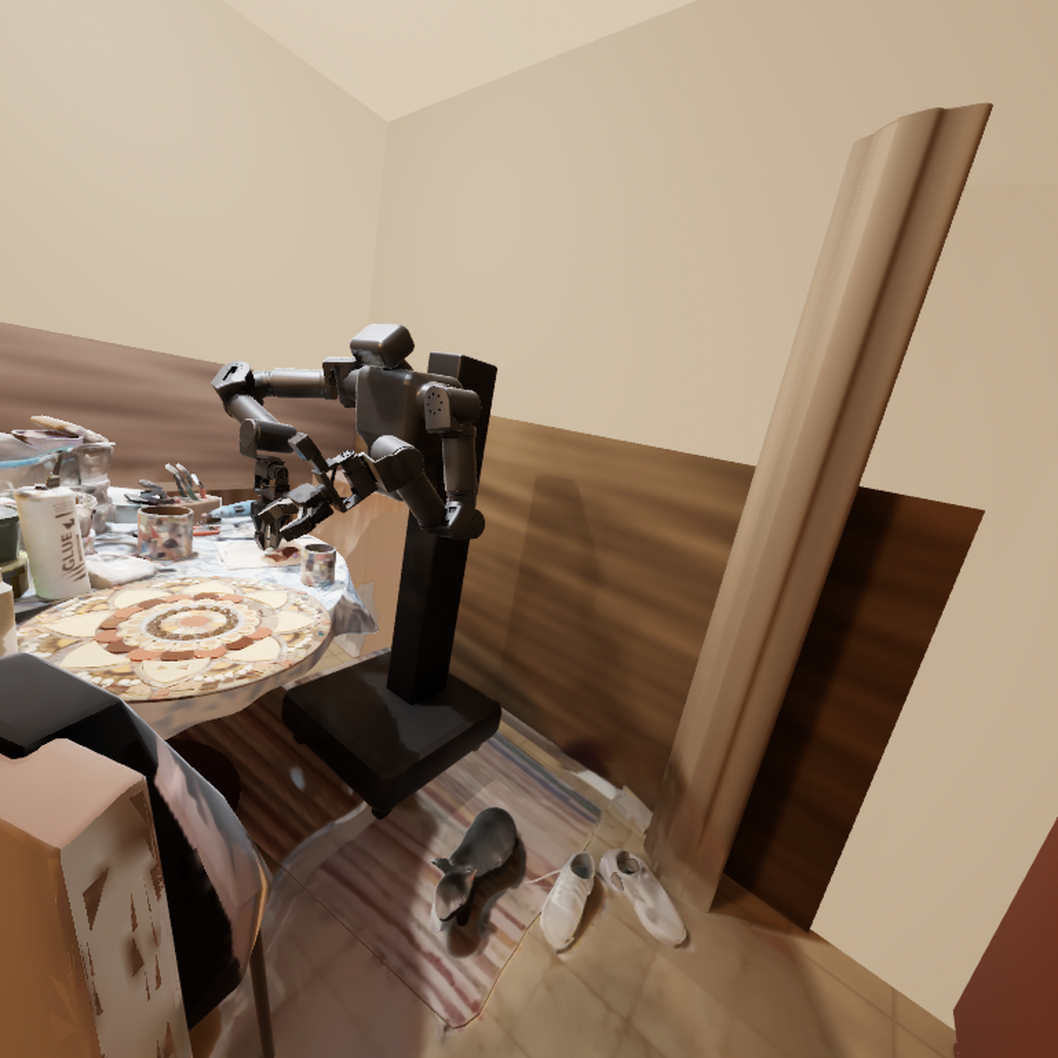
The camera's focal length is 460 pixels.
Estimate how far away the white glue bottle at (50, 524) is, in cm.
88.9
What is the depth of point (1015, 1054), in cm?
86.3
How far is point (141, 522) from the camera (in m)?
1.130
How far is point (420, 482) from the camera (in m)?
1.034
